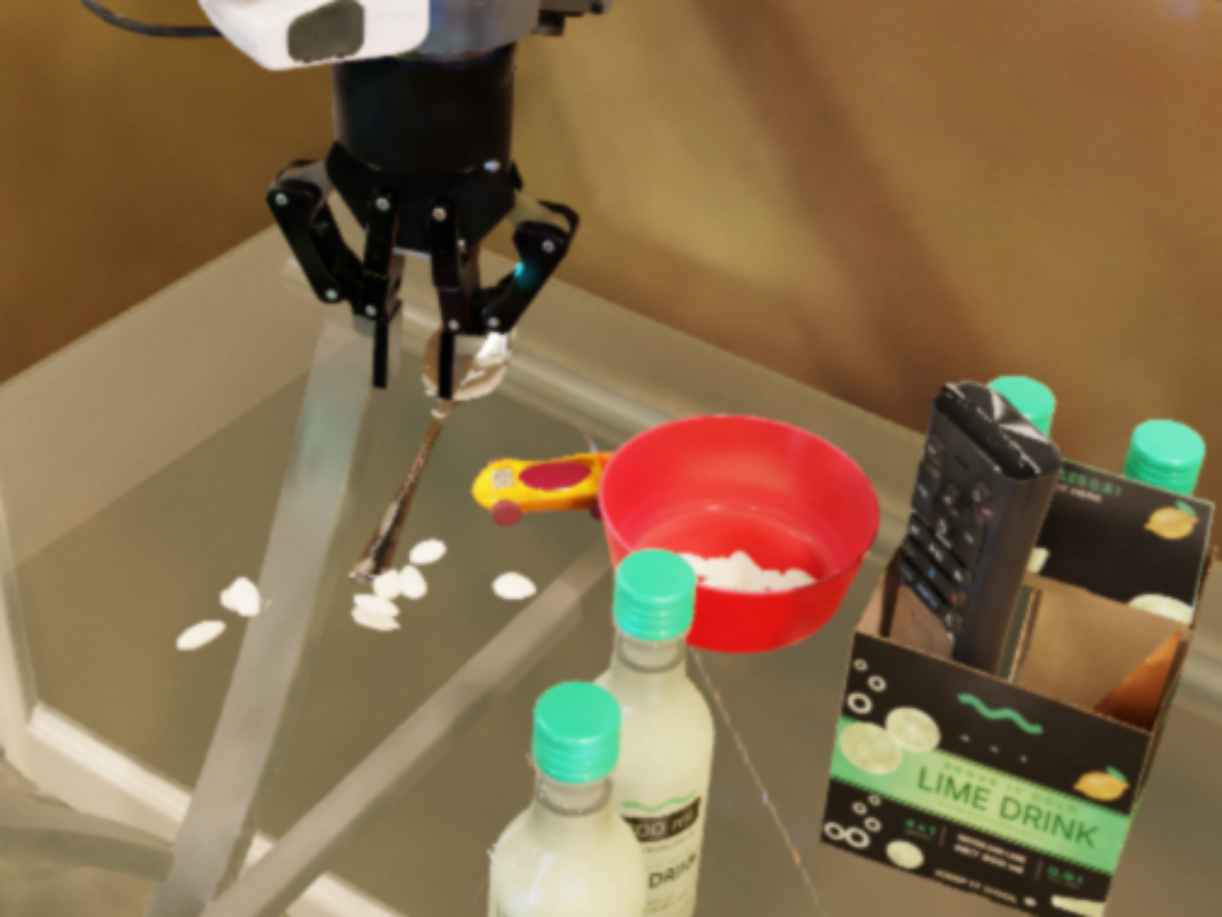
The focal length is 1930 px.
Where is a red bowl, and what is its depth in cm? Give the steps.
Position in the image: (663, 474)
Endpoints: (646, 429), (832, 615)
Size in pixels = √((832 − 646)² + (615 − 429)²) = 263 px
True size ≈ 12.0 cm
Distance from the camera = focal length × true size / size in pixels = 1930 × 12.0 / 263 = 88.1 cm
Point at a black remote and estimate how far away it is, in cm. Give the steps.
Position in the image: (956, 588)
Endpoints: (911, 506), (1035, 545)
Size in pixels = √((1035 − 911)² + (545 − 506)²) = 130 px
True size ≈ 4.6 cm
Distance from the camera = focal length × true size / size in pixels = 1930 × 4.6 / 130 = 68.3 cm
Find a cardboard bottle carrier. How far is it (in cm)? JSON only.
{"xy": [1002, 796], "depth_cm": 68.5}
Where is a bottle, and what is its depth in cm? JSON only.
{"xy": [537, 876], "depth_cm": 57.4}
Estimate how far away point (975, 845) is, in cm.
70.5
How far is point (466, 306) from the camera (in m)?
0.842
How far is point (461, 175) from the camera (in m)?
0.805
